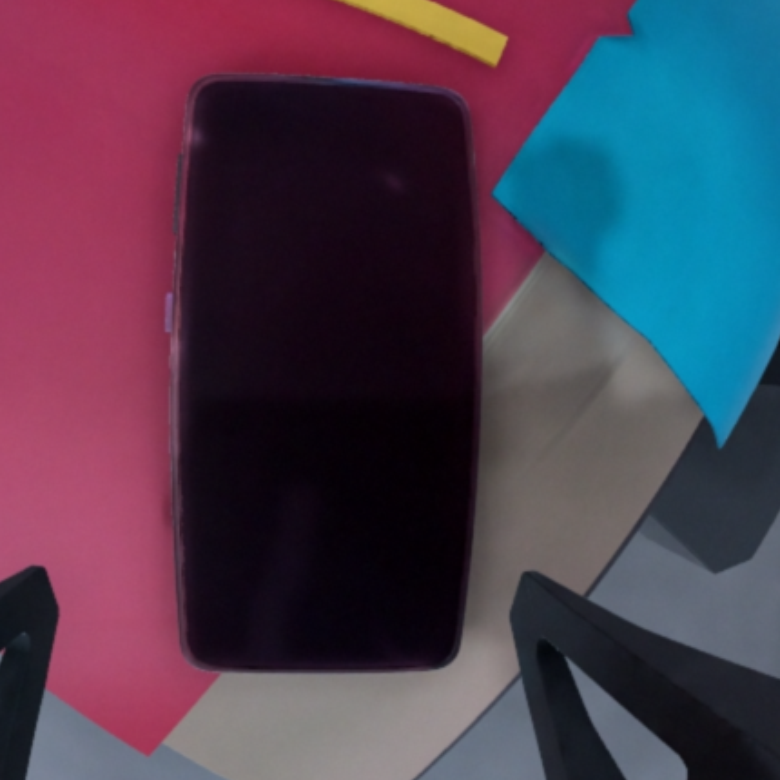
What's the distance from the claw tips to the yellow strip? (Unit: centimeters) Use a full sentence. From the fingertips, the distance to the yellow strip comes to 16.5 centimetres.
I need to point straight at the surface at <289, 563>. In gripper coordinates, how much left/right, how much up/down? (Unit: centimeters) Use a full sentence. The gripper should go 0.1 centimetres to the right and 1.6 centimetres down.
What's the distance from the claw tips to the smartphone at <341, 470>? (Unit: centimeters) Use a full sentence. From the fingertips, the distance to the smartphone comes to 4.3 centimetres.
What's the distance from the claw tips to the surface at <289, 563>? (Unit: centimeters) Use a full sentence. From the fingertips, the distance to the surface at <289, 563> comes to 3.5 centimetres.
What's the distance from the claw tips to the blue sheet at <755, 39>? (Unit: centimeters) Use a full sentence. From the fingertips, the distance to the blue sheet comes to 26.4 centimetres.
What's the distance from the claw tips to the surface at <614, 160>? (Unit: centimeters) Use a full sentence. From the fingertips, the distance to the surface at <614, 160> comes to 15.5 centimetres.
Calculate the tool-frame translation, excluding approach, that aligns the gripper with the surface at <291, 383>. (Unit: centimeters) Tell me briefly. Move 0.3 centimetres to the right and 2.9 centimetres up.
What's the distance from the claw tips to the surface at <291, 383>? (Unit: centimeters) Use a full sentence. From the fingertips, the distance to the surface at <291, 383> comes to 5.5 centimetres.
